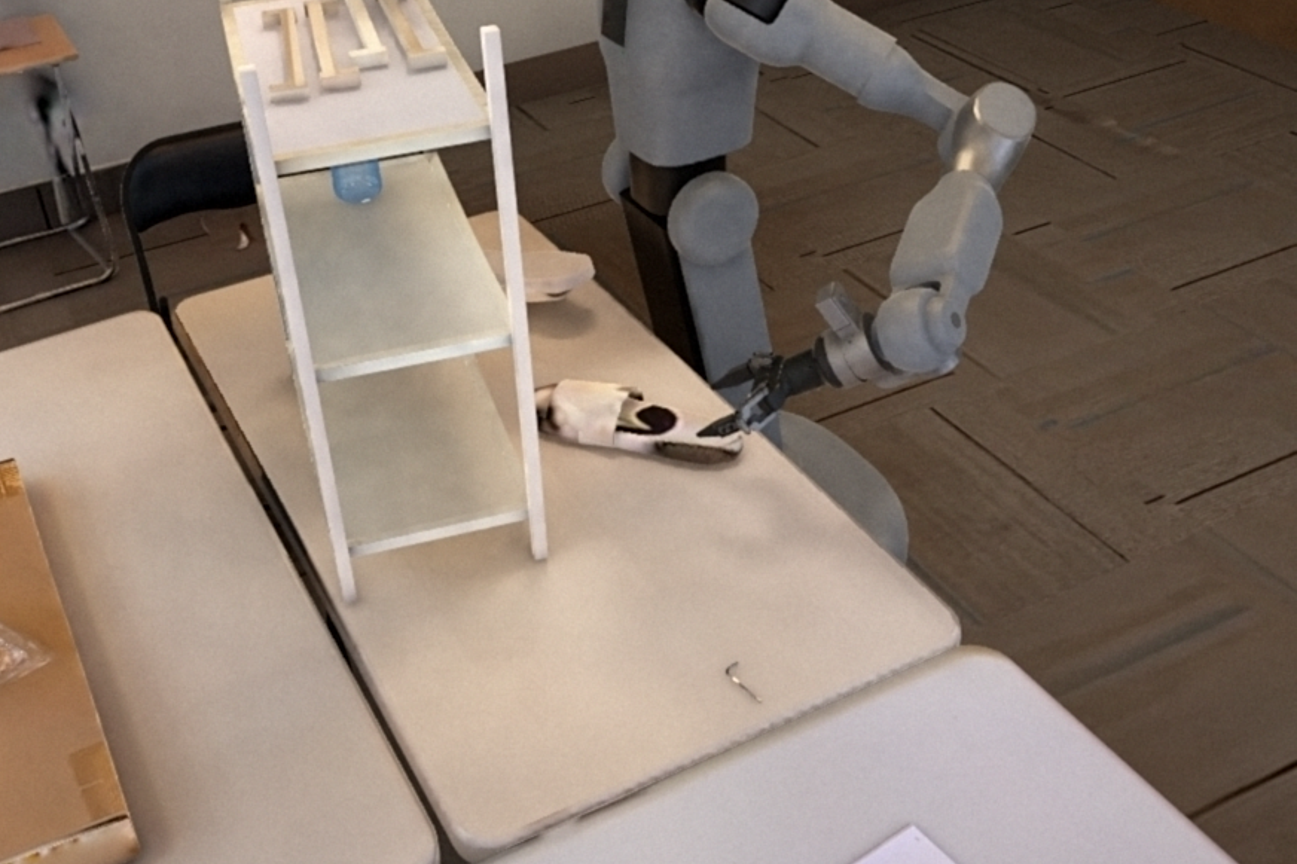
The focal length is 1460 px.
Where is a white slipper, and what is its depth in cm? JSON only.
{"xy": [579, 400], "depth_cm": 198.0}
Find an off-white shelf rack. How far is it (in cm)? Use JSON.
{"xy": [402, 381], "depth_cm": 202.1}
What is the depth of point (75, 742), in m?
1.519
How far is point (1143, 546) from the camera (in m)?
2.842
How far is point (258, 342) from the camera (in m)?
2.270
